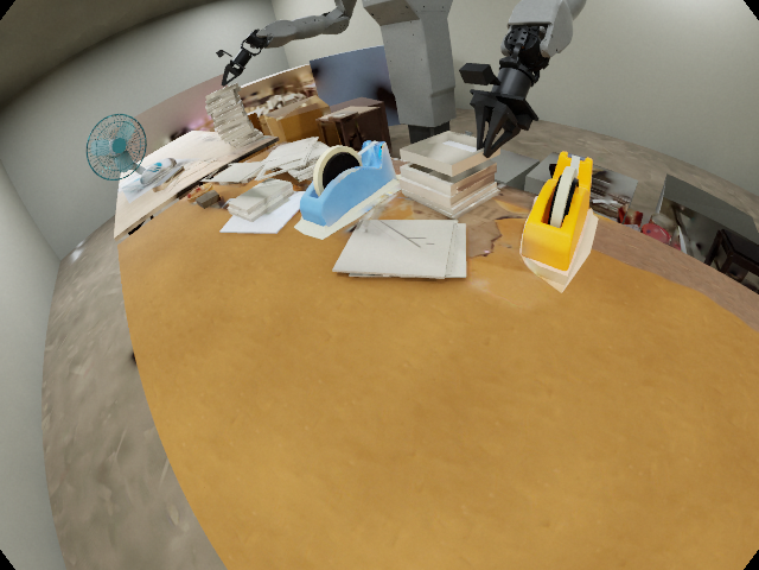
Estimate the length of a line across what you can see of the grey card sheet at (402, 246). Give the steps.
True size ≈ 14.8 cm
Opposite edges: (347, 243), (449, 249)
Size in pixels = √((449 - 347)² + (249 - 243)²) = 102 px
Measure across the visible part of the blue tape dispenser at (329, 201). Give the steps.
True size ≈ 21.6 cm
Opposite edges: (295, 224), (391, 160)
Size in pixels = √((391 - 295)² + (224 - 160)²) = 115 px
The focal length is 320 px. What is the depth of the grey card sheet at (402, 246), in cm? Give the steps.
Depth = focal length × true size / size in pixels = 320 × 14.8 / 102 = 46.4 cm
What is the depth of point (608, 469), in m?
0.192
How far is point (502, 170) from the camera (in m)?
1.969
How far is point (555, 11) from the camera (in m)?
0.336
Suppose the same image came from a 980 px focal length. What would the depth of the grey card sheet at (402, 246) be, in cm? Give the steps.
Depth = focal length × true size / size in pixels = 980 × 14.8 / 102 = 142.2 cm
